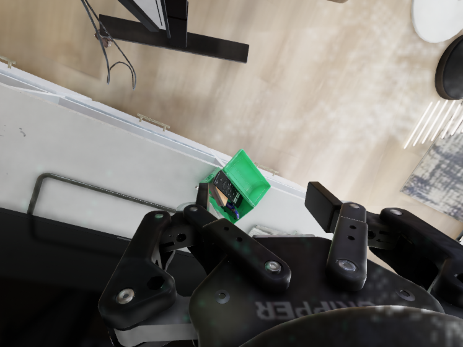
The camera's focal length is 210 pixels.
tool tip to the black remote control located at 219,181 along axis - 0.289 metres
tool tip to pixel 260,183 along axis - 0.381 metres
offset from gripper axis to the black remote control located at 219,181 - left 0.025 metres, down 0.119 metres
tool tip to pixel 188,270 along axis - 0.227 metres
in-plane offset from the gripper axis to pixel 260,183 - right 0.092 metres, down 0.167 metres
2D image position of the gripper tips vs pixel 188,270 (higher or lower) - higher
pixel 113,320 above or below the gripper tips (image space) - below
